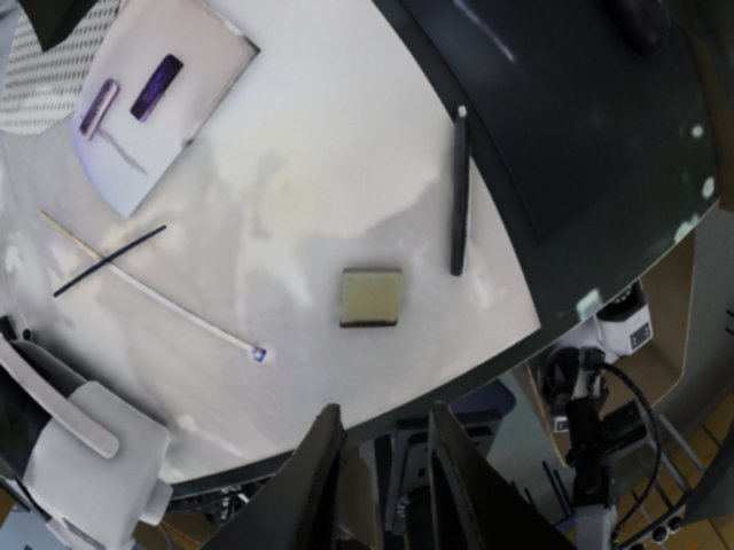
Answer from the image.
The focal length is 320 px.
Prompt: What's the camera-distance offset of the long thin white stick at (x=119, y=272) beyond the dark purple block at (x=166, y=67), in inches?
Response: 2.0 inches

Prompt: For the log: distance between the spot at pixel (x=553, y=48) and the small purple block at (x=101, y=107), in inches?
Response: 10.2 inches

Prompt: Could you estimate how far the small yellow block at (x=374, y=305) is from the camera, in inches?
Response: 6.9 inches

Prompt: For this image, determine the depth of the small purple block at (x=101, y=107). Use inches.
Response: 4.6 inches

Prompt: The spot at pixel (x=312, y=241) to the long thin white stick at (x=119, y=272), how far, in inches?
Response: 5.3 inches

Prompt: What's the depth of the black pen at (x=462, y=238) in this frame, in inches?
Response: 6.3 inches

